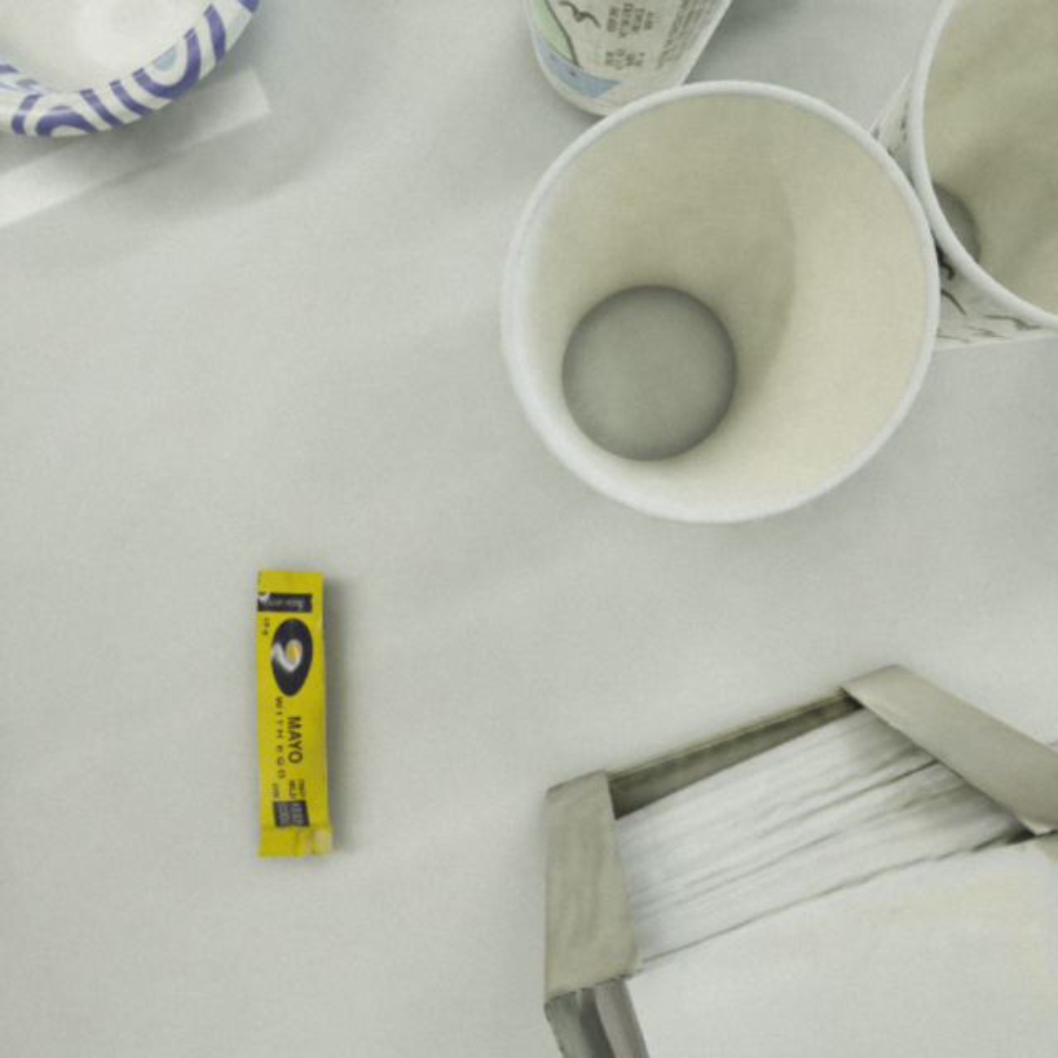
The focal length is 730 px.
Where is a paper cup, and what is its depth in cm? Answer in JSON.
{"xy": [756, 356], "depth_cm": 23.2}
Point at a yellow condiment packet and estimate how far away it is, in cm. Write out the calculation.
Pixel: (301, 648)
Endpoints: (292, 570), (295, 855)
Span in the image = sqrt((295 - 292)^2 + (855 - 570)^2) = 285 px
Real span: about 10.6 cm
Distance from the camera = focal length * real span / span in the image = 730 * 10.6 / 285 = 27.2 cm
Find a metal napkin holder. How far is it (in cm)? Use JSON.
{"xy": [590, 863], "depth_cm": 21.0}
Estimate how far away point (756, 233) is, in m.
0.193
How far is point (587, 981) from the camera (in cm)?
16.3
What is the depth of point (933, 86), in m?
0.196
